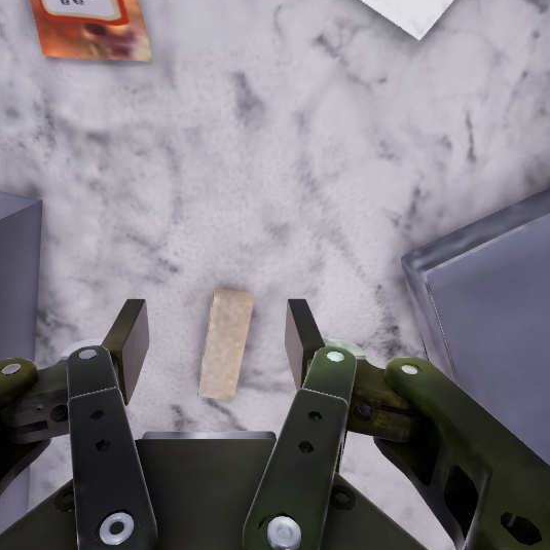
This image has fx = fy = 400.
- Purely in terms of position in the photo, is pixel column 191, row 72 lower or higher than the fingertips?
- higher
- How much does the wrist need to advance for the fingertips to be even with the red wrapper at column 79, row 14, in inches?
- 3.5 inches
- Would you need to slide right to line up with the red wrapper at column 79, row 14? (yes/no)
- no
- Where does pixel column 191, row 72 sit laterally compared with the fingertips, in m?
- 0.016 metres left
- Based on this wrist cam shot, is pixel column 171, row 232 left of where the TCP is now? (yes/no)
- yes
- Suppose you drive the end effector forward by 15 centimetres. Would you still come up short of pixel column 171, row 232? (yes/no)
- no
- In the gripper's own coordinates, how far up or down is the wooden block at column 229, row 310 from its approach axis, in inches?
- 1.5 inches down
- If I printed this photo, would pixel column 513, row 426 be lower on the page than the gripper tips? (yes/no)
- yes
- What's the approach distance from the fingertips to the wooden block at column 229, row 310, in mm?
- 81 millimetres
